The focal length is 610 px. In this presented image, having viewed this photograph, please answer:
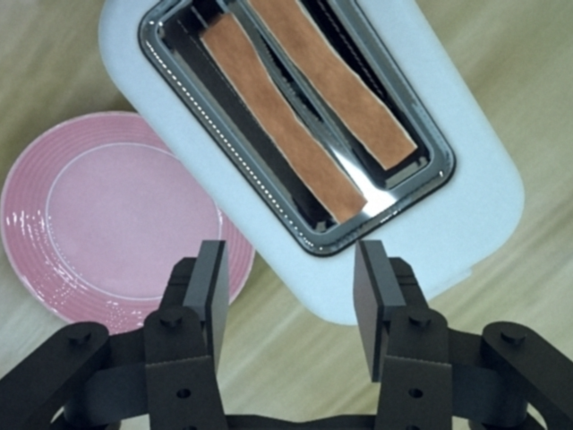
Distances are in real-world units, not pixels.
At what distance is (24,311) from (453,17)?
41.2 cm

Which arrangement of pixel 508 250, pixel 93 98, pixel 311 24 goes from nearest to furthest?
pixel 311 24
pixel 93 98
pixel 508 250

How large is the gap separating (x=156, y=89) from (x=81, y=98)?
0.186 m

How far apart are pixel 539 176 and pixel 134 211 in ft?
1.031

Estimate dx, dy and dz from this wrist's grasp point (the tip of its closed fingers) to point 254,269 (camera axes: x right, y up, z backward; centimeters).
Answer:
(-2.8, -2.7, -33.0)

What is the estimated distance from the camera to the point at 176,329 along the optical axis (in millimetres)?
129

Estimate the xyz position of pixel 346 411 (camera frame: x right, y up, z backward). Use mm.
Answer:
(55, -183, -567)

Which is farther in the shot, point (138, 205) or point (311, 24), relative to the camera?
point (138, 205)

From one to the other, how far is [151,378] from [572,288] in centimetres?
48.8

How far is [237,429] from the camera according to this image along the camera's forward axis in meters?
0.104

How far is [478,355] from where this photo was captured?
130 mm

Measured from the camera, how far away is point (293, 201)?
318mm

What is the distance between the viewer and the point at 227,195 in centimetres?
30.2

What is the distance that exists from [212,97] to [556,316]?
0.382 metres

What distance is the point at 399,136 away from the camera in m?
0.265

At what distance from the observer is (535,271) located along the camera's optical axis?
508 mm

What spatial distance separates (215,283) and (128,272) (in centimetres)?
36.5

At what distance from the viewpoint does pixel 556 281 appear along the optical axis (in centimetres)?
51.3

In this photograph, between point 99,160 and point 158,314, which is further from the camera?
point 99,160

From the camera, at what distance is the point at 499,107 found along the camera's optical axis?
45.0 cm

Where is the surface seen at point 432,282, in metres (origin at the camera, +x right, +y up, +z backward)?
(0.078, -0.036, -0.326)

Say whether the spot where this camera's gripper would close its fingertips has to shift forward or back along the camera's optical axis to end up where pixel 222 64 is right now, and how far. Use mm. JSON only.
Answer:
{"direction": "forward", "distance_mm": 84}

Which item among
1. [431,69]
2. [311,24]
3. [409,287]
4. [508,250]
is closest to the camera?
[409,287]

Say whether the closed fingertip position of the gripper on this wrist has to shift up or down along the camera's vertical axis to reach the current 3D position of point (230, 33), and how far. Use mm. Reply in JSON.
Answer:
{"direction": "up", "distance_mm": 93}

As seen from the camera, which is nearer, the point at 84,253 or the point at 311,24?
the point at 311,24

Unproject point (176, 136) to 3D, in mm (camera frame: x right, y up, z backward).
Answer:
(-52, 37, -289)

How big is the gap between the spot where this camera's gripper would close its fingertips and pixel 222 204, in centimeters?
14.0
